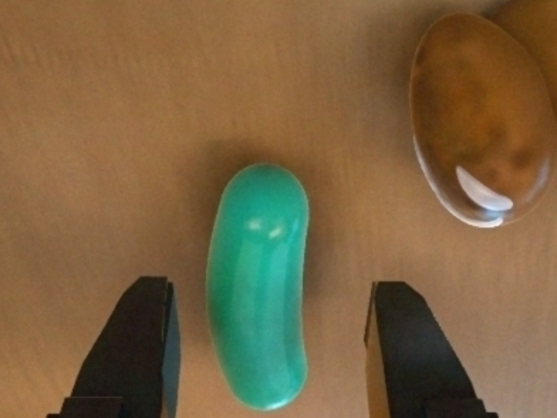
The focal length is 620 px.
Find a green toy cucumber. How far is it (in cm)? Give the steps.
Pixel: (273, 330)
Edge pixels: (206, 286), (302, 287)
Size in pixels = sqrt((302 - 206)^2 + (287 - 286)^2) = 96 px
True size ≈ 2.3 cm
Depth = focal length * true size / size in pixels = 620 * 2.3 / 96 = 14.9 cm
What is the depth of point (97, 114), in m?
0.14
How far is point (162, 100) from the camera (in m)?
0.14
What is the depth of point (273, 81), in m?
0.14
